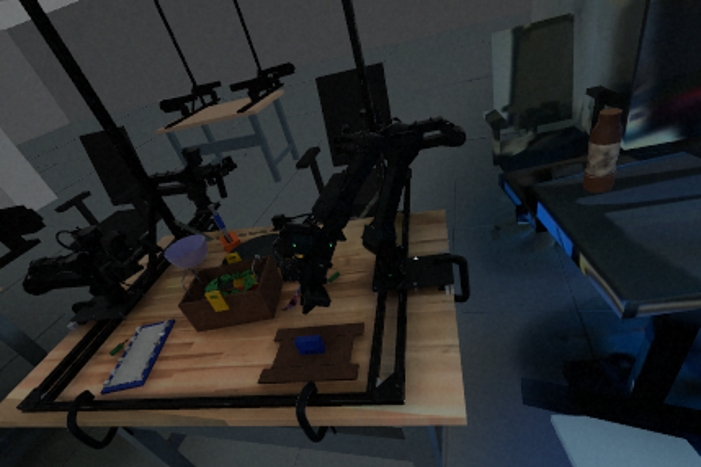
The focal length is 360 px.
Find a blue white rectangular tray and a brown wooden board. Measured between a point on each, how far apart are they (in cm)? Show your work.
Blue white rectangular tray: pixel (144, 338), depth ≈ 103.8 cm
Brown wooden board: pixel (299, 360), depth ≈ 83.4 cm
Difference across the image ≈ 48.4 cm
Depth difference = 103.8 - 83.4 = 20.4 cm
Distance = sqrt(difference across the image^2 + depth difference^2) = sqrt(48.4^2 + 20.4^2) = 52.5 cm
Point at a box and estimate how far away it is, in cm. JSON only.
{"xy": [209, 319], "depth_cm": 99.0}
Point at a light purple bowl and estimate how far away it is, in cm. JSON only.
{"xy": [188, 250], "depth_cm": 137.8}
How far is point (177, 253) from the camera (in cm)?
135.2
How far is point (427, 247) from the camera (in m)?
1.08
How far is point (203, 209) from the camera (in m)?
1.66
